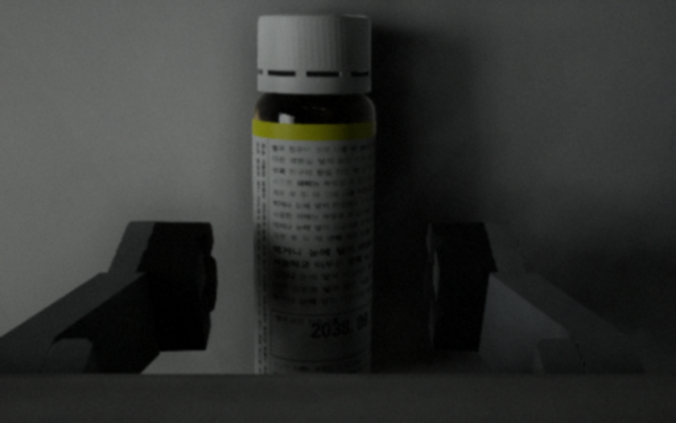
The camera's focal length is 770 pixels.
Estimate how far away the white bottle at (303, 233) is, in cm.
14.8
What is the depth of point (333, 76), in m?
0.136
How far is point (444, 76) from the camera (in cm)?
15.7
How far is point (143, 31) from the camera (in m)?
0.156
